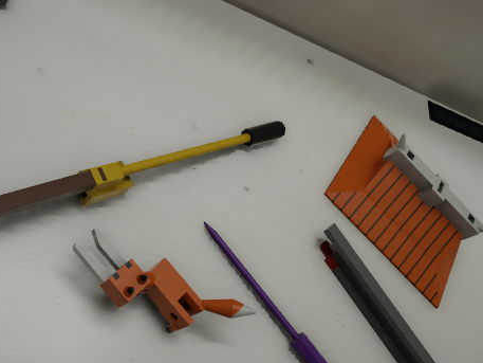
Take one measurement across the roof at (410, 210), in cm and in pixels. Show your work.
Actual size ≈ 16.4 cm
Edge pixels: (351, 150), (455, 256)
Size in the image = √((455 − 351)² + (256 − 150)²) = 148 px
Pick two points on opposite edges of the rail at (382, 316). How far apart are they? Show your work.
Actual size ≈ 2.8 cm
Edge pixels: (370, 325), (395, 308)
Size in the image = √((395 − 370)² + (325 − 308)²) = 30 px
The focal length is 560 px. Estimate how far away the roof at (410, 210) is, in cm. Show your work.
Depth = focal length × actual size ÷ size in the image = 560 × 16.4 ÷ 148 = 62.1 cm
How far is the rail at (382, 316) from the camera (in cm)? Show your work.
Depth = focal length × actual size ÷ size in the image = 560 × 2.8 ÷ 30 = 52.3 cm
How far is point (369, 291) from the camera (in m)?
0.50
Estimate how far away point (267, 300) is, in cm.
45.9
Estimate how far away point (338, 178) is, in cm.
57.1
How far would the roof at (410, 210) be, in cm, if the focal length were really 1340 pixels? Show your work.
Depth = focal length × actual size ÷ size in the image = 1340 × 16.4 ÷ 148 = 148.5 cm
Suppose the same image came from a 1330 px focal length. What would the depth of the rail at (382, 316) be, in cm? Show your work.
Depth = focal length × actual size ÷ size in the image = 1330 × 2.8 ÷ 30 = 124.1 cm
